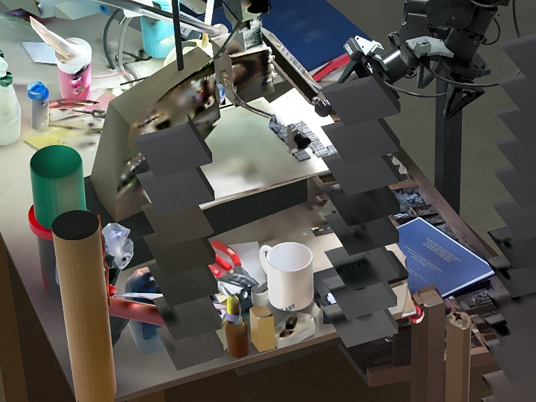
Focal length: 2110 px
viewer distance to the tan cylinder at pixel (75, 227):
3.34 m
length of the square bottle at pixel (266, 329):
0.12 m
the white mug depth from viewpoint:
3.68 m
